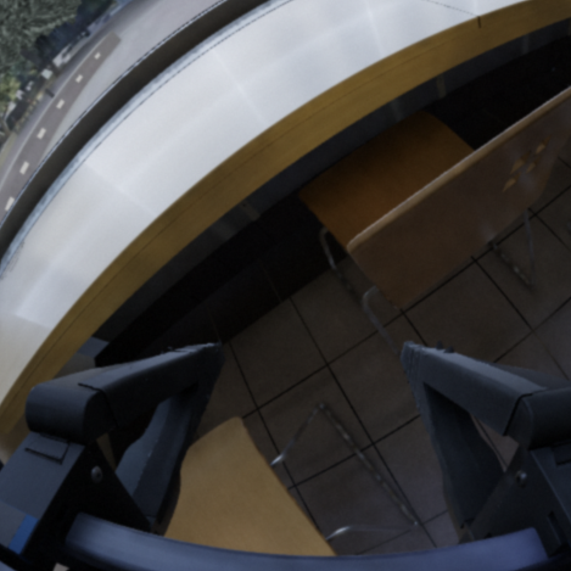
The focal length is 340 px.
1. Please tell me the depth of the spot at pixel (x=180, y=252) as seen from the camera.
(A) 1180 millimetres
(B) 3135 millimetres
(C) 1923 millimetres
A
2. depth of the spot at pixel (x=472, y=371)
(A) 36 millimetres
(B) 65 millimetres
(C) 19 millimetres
B
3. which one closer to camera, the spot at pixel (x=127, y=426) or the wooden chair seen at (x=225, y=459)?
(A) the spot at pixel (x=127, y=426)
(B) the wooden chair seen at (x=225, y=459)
B
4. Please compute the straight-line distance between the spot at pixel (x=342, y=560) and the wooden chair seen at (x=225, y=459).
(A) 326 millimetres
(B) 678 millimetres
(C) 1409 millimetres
B
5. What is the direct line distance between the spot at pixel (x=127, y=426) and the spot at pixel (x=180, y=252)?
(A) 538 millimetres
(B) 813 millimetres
B
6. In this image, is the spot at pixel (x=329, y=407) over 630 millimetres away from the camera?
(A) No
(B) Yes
B
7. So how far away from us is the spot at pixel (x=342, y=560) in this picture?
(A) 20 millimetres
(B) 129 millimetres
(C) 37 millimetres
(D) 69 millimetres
C
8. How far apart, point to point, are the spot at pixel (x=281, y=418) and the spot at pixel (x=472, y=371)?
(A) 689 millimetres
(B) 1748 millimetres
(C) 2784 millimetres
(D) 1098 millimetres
D
